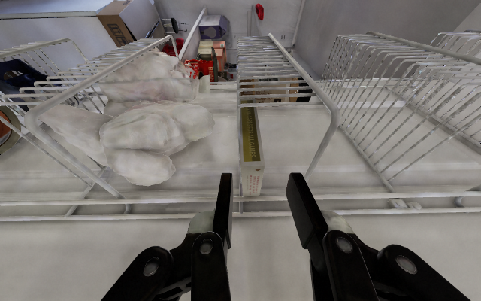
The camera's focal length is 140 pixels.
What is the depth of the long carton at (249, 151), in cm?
11.0
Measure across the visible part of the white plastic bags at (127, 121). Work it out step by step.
Actual size ≈ 18.9 cm
Endpoints: (93, 159), (182, 63)
Apparent size = √((182 − 93)² + (159 − 63)²) = 131 px
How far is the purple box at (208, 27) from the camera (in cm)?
94.9
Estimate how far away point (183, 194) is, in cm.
18.1
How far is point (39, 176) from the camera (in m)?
0.212
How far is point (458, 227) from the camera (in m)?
0.150
